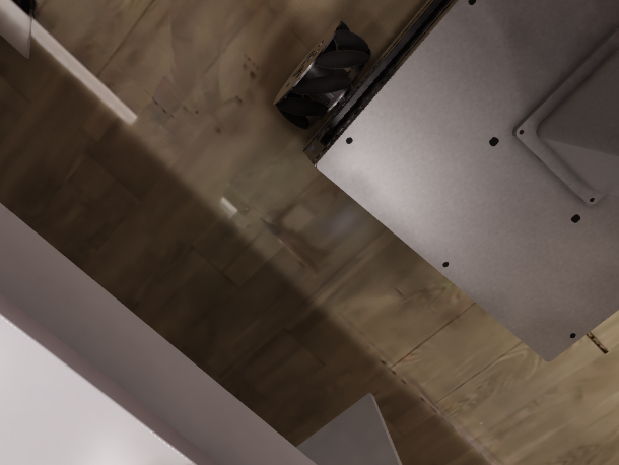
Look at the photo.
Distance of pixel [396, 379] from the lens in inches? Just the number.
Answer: 54.1
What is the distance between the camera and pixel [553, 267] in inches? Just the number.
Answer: 37.7
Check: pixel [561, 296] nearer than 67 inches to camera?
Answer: Yes.
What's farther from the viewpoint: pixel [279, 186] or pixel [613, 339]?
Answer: pixel [613, 339]
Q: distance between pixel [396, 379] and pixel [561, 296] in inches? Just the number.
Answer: 20.3
